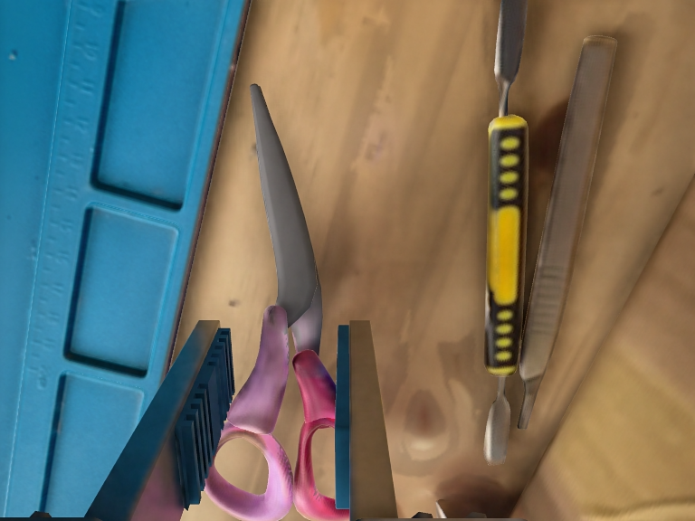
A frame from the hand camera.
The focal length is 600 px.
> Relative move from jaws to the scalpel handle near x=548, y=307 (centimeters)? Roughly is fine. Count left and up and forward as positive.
[-8, +1, +2]
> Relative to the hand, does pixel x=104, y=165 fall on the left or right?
left
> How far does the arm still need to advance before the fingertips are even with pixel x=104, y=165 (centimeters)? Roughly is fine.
2
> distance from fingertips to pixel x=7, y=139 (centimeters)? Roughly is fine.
10
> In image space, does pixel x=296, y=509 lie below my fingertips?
yes
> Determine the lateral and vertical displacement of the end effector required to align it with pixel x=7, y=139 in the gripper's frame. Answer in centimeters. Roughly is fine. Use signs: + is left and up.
[+8, +6]
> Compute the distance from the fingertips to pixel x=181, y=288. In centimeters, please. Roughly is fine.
4
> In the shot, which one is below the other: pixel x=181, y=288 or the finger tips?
the finger tips
